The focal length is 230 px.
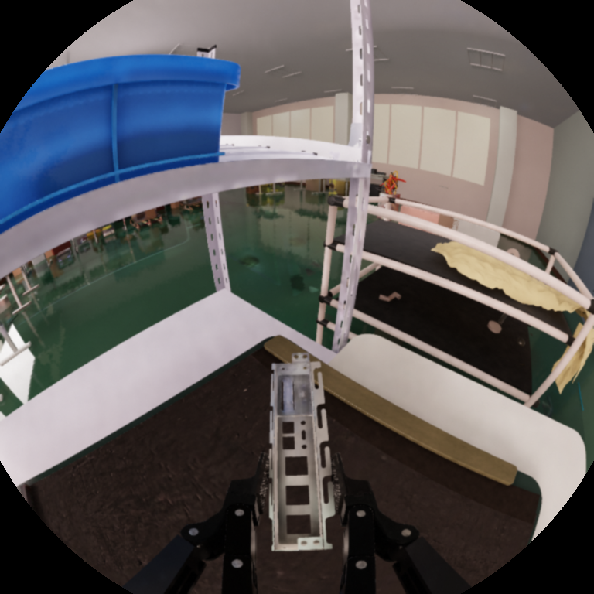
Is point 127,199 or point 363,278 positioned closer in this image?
point 127,199

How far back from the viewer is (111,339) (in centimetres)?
125.4

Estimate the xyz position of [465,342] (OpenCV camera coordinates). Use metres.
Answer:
(0.644, 0.172, 0.718)

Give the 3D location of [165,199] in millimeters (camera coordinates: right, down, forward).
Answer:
(-79, -59, 117)

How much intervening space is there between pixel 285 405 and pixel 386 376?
0.258 m

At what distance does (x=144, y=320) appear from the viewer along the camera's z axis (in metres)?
1.449

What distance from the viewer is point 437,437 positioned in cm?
22.0

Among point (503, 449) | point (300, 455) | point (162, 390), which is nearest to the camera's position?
point (300, 455)

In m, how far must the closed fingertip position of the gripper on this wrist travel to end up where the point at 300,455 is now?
0.014

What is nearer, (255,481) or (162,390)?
(255,481)

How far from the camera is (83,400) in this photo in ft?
1.097

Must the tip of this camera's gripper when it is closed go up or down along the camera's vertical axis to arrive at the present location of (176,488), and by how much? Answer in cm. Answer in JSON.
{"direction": "down", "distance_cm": 11.6}

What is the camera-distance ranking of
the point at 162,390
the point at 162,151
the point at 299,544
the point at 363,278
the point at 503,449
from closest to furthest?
the point at 299,544
the point at 162,151
the point at 503,449
the point at 162,390
the point at 363,278

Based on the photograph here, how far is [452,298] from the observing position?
971 millimetres

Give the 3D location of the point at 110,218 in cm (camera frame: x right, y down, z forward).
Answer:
(-10.2, -4.3, 9.5)

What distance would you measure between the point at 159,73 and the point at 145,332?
624mm

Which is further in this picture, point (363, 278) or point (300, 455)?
point (363, 278)

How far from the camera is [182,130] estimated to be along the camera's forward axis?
10.4 centimetres

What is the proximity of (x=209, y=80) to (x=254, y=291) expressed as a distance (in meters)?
1.722

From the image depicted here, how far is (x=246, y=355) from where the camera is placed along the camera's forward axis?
36.0 cm

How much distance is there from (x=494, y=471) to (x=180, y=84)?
0.471 m

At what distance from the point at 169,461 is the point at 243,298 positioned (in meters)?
1.534

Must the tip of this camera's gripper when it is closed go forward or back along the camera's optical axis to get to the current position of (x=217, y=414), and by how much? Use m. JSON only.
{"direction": "forward", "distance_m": 0.149}

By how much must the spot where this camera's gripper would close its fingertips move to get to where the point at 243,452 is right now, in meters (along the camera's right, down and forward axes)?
(-0.064, 0.083, 0.108)

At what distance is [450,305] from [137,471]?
1183mm

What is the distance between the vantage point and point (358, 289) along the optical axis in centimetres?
102.5

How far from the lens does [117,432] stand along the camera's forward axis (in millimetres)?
216
